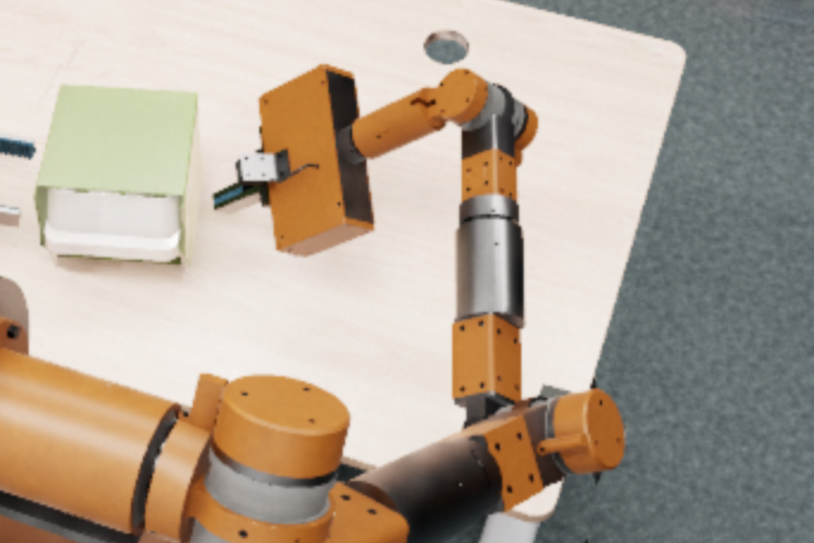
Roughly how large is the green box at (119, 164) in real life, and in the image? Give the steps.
Actual size ~ 17.2 cm
Endpoints: (112, 259), (125, 88)
Size in pixels = sqrt((125 - 112)**2 + (259 - 88)**2) = 171 px
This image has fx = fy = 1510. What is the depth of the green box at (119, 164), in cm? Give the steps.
Depth = focal length * actual size / size in pixels = 1510 * 17.2 / 171 = 151.9 cm
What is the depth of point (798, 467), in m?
2.058
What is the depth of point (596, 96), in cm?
162.4
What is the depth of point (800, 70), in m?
2.412
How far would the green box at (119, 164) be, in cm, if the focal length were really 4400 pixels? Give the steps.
Depth = focal length * actual size / size in pixels = 4400 * 17.2 / 171 = 442.6 cm
